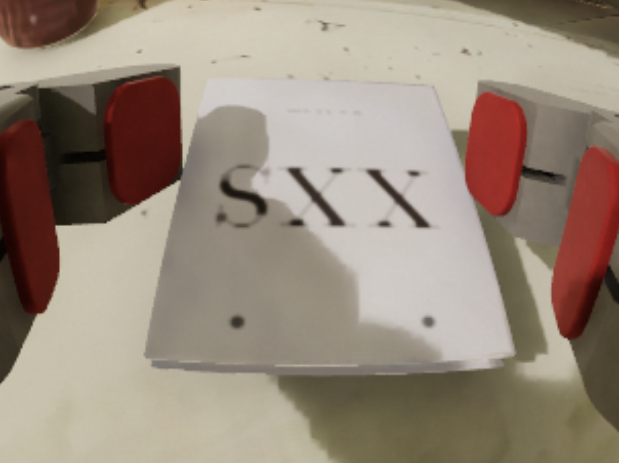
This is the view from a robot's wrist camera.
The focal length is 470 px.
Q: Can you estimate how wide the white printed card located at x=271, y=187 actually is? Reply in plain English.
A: Looks like 0.089 m.
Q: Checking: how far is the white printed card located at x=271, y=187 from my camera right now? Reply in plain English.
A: 0.136 m from the camera.
